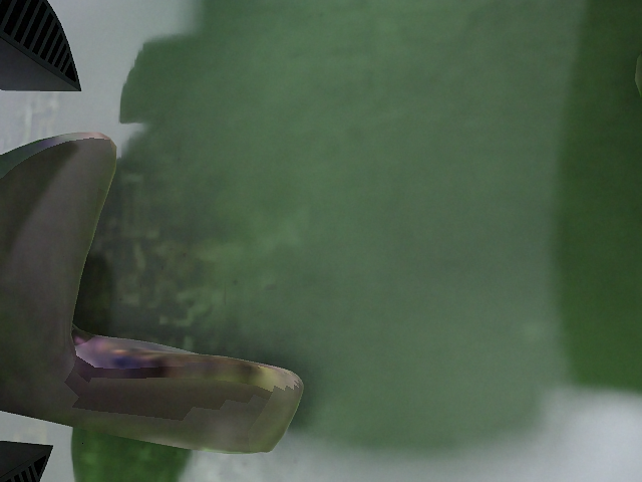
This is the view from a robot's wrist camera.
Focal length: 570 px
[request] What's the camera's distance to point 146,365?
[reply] The distance from the camera to point 146,365 is 14.7cm.
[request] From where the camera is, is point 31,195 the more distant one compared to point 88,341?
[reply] nope
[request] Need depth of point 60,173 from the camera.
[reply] The distance between the camera and point 60,173 comes out to 15.4cm.
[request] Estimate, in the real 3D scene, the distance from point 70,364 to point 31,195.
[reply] The Euclidean distance from point 70,364 to point 31,195 measures 4.5cm.
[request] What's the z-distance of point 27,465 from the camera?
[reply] The camera is separated from point 27,465 by 14.1cm.
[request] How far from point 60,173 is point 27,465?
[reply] Straight-line distance, point 27,465 to point 60,173: 7.5cm.
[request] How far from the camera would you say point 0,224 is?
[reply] Along the camera's viewing axis, point 0,224 is 14.2cm out.
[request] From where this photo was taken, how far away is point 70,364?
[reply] The depth of point 70,364 is 14.7cm.
